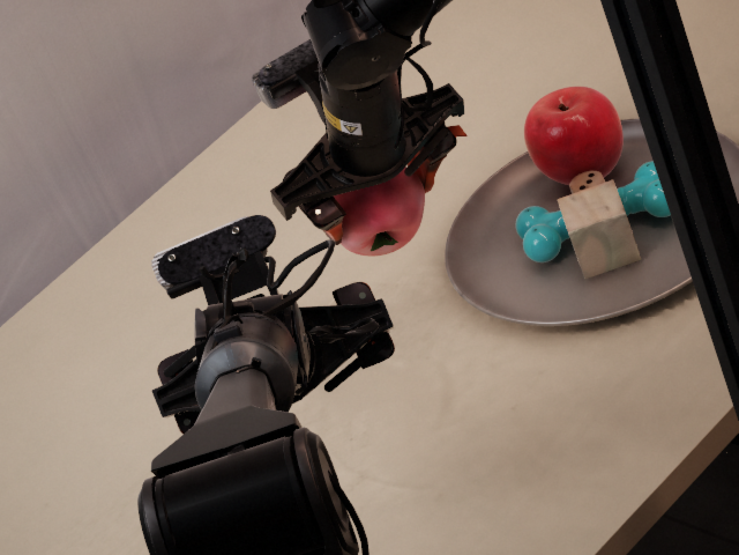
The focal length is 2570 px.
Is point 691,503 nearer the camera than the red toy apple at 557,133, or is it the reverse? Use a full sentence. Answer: Of point 691,503 and the red toy apple at 557,133, the camera is closer to the red toy apple at 557,133.
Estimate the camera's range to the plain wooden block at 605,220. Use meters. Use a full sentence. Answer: Relative to the camera, the plain wooden block at 605,220 sits at a depth of 2.01 metres.
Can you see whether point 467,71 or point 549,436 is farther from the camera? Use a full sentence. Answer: When point 467,71 and point 549,436 are compared by camera distance, the farther is point 467,71.
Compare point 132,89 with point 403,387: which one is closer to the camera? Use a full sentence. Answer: Of point 132,89 and point 403,387, the camera is closer to point 403,387.
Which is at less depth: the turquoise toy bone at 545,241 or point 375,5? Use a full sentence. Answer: Of the two, the turquoise toy bone at 545,241 and point 375,5, the one nearest the camera is point 375,5.
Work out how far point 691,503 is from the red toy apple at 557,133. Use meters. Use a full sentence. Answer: From point 691,503 to the red toy apple at 557,133 it is 0.92 metres.
